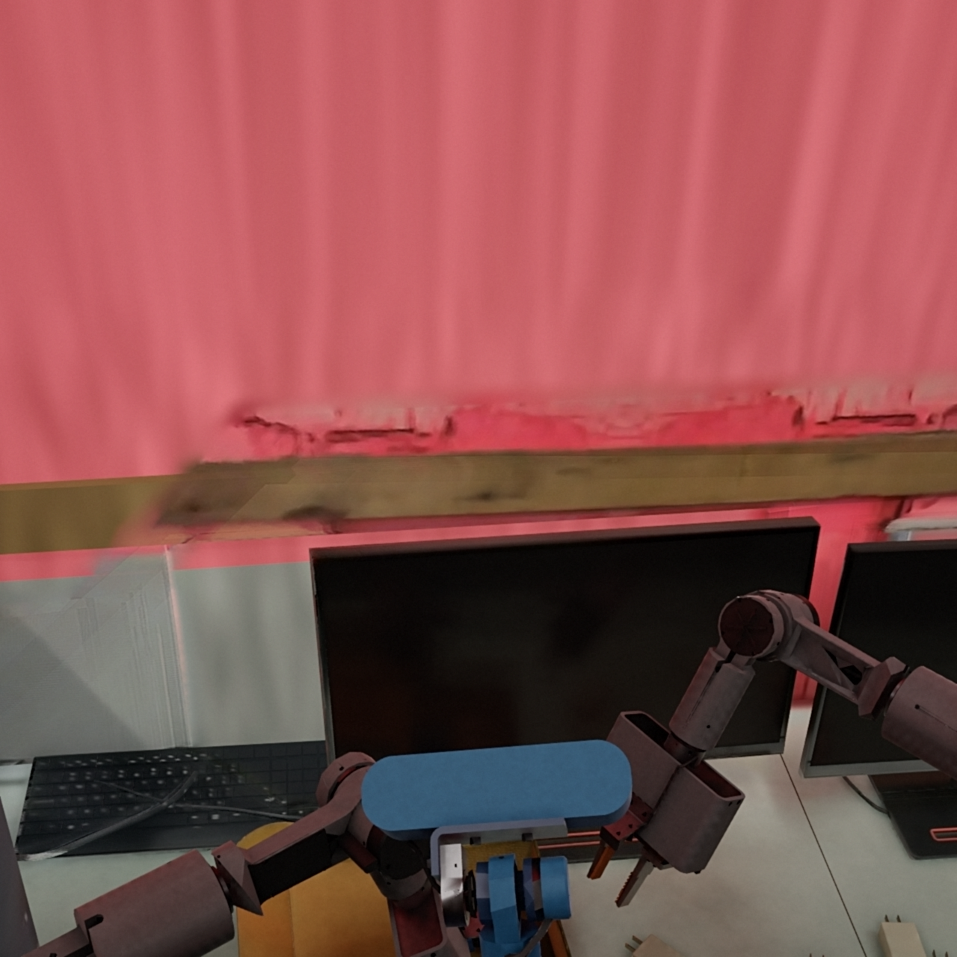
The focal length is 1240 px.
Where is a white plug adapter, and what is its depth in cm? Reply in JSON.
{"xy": [905, 945], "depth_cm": 125.7}
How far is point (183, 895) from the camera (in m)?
0.878
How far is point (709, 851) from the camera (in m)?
1.141
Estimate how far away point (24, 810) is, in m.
1.387
